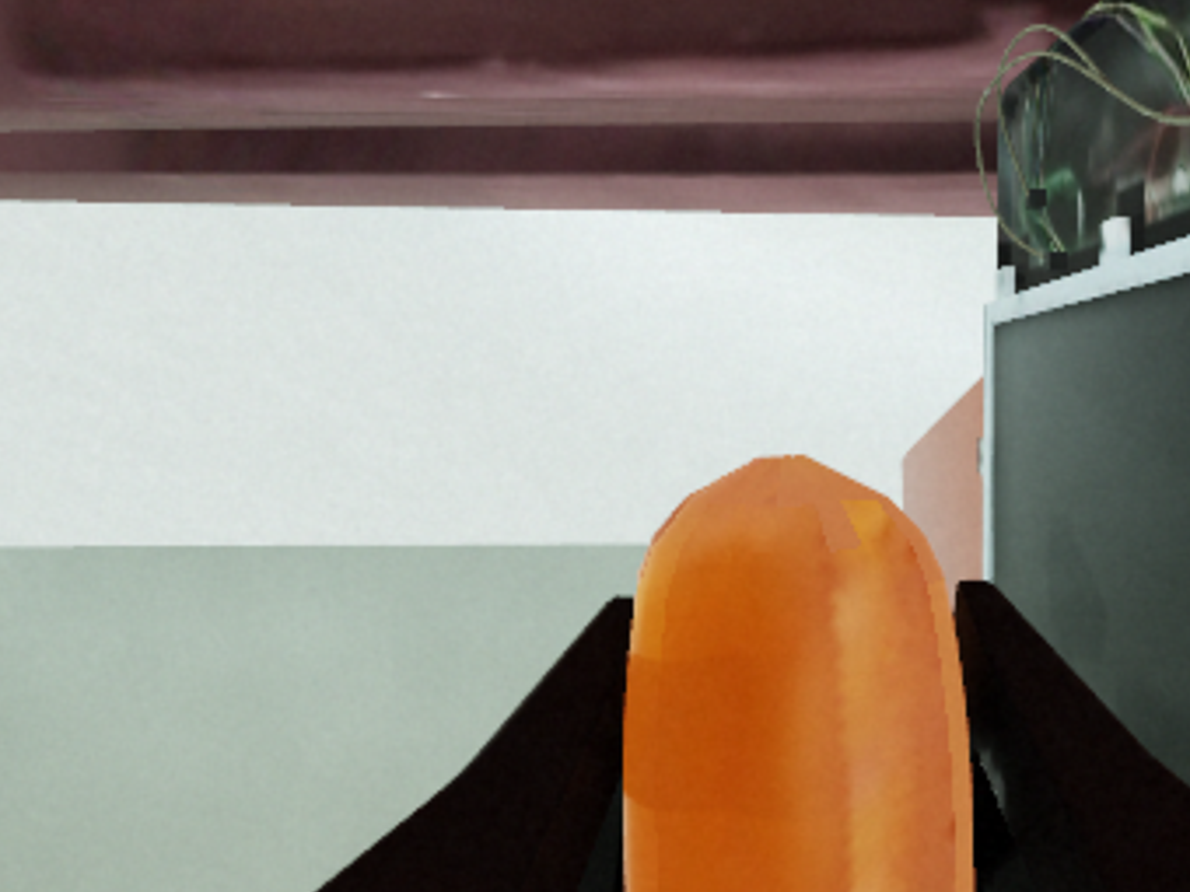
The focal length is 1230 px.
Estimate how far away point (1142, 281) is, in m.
0.324
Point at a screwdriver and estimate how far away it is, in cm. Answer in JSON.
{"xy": [768, 722], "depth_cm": 8.9}
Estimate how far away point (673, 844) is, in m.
0.092
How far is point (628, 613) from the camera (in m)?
0.106
